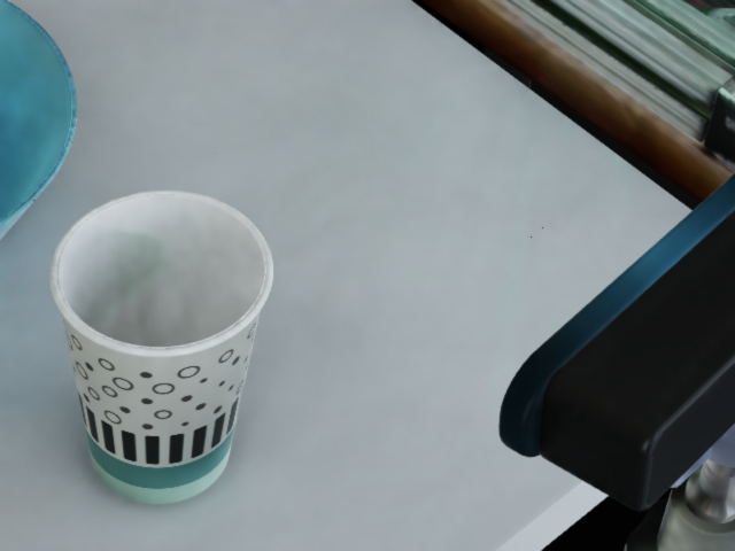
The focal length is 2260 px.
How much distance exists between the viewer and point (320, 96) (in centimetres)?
109.8

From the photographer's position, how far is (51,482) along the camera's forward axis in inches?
36.98

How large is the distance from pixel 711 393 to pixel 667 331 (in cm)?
1.7

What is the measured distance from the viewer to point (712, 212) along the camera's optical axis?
0.524 m

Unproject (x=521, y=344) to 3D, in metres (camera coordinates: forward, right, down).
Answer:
(1.006, 0.069, 0.031)

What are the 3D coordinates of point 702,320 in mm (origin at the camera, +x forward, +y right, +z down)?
(498, 74, 10)

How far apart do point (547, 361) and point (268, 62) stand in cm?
63.9

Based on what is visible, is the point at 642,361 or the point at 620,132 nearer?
the point at 642,361

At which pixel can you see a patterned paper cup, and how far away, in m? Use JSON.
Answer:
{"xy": [137, 342], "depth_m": 0.945}

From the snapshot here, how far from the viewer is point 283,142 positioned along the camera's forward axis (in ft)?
3.531

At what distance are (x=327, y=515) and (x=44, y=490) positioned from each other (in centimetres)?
11.8

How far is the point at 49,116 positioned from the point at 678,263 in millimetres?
541

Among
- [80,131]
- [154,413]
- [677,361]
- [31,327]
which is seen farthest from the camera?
[80,131]

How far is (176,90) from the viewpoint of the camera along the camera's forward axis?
109.4cm

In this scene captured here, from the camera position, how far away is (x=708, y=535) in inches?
23.61

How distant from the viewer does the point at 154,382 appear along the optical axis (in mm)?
860

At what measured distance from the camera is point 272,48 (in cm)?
111.7

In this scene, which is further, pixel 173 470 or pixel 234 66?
pixel 234 66
